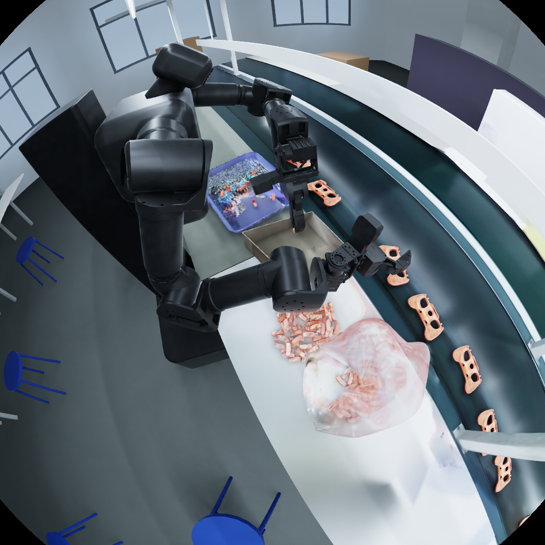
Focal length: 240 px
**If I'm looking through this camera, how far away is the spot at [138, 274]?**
769 mm

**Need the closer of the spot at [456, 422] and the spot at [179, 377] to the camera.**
the spot at [456, 422]

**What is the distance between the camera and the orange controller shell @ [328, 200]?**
841 mm

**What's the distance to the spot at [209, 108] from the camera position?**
1457 mm

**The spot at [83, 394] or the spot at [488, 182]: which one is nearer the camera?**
the spot at [488, 182]

